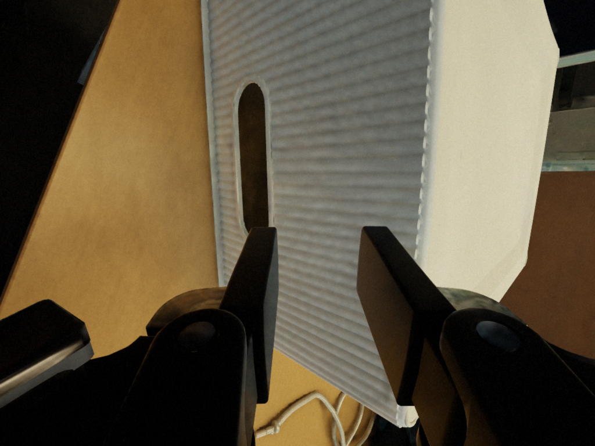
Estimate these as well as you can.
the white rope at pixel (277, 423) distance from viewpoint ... 29 cm.
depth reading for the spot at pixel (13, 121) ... 64 cm.
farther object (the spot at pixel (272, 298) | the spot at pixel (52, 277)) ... The spot at pixel (52, 277).
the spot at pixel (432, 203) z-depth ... 11 cm.
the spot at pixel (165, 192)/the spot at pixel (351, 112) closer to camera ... The spot at pixel (351, 112).
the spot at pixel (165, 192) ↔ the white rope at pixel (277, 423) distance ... 26 cm.
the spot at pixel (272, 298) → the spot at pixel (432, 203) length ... 8 cm.
